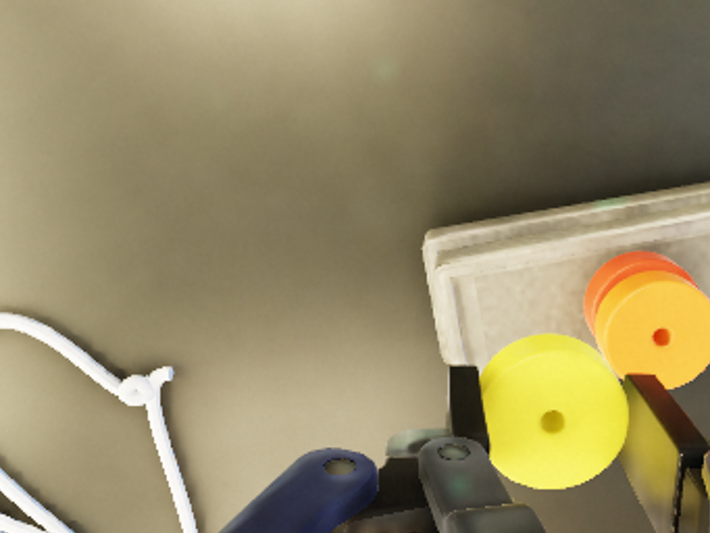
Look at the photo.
* **camera-to-yellow disc @ 559,390 distance:** 156 mm
* **camera proximity the orange disc @ 673,315 vs the spot at pixel 615,484:** The orange disc @ 673,315
* **camera depth of the spot at pixel 631,509:** 307 mm
* **depth diff the spot at pixel 394,223 - the spot at pixel 686,342:** 81 mm
* **depth of the spot at pixel 407,15:** 261 mm
* **depth margin the spot at pixel 132,90 over the spot at pixel 698,436:** 147 mm
* **3D distance between the spot at pixel 407,15 and the orange disc @ 673,315:** 141 mm
